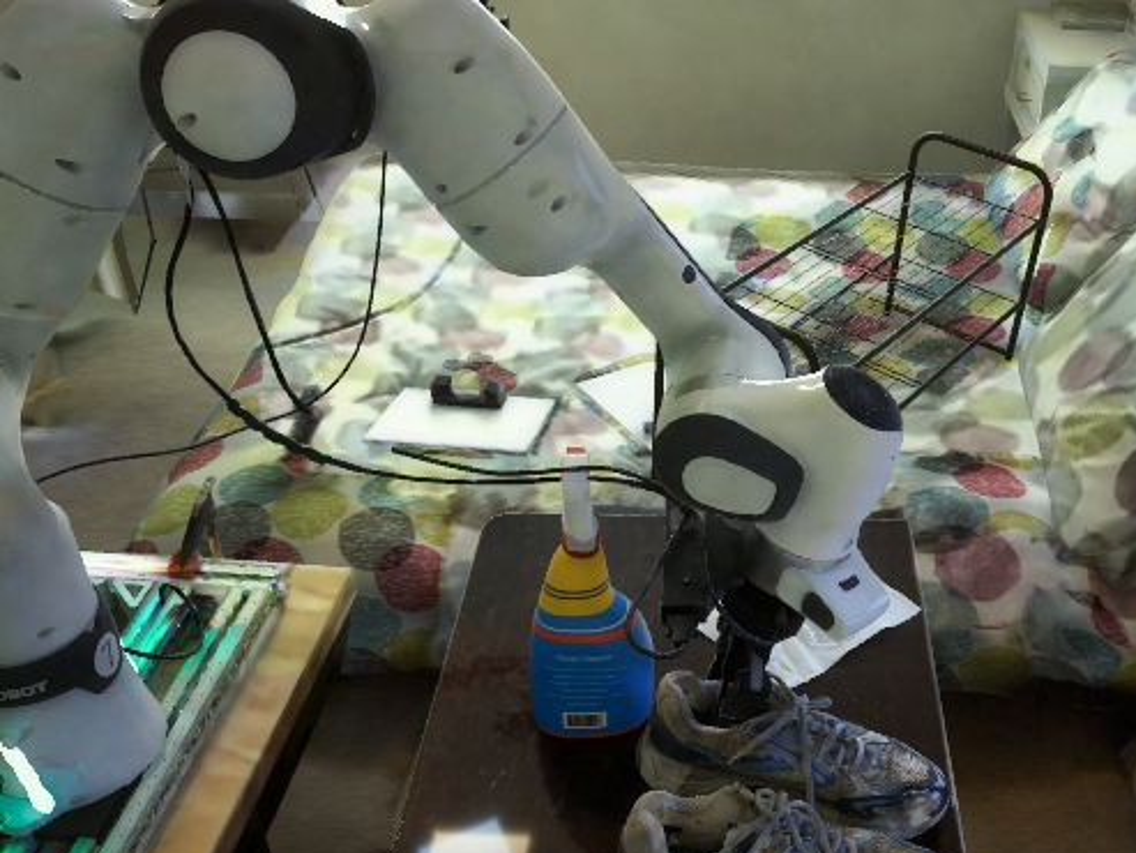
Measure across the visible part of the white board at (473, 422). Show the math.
Real span ≈ 29.5 cm
Edge pixels: (380, 415), (541, 428)
Span in the image = √((541 − 380)² + (428 − 415)²) = 162 px
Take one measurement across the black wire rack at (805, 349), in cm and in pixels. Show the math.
Real span ≈ 34.3 cm
Edge pixels: (860, 200), (972, 348)
Span in the image = √((972 − 860)² + (348 − 200)²) = 186 px
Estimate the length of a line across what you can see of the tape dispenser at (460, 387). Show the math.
Real span ≈ 13.7 cm
Edge pixels: (431, 385), (506, 392)
Span in the image = √((506 − 431)² + (392 − 385)²) = 75 px
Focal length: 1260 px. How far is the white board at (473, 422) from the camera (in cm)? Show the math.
Distance from the camera = focal length × real span / span in the image = 1260 × 29.5 / 162 = 229.4 cm
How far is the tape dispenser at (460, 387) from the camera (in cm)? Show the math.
Distance from the camera = focal length × real span / span in the image = 1260 × 13.7 / 75 = 230.2 cm
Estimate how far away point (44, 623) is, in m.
0.919
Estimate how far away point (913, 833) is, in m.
1.074
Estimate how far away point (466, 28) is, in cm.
74.8
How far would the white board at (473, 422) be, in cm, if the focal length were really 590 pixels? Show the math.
Distance from the camera = focal length × real span / span in the image = 590 × 29.5 / 162 = 107.4 cm
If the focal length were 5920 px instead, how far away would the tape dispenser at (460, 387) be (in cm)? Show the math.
Distance from the camera = focal length × real span / span in the image = 5920 × 13.7 / 75 = 1081.4 cm
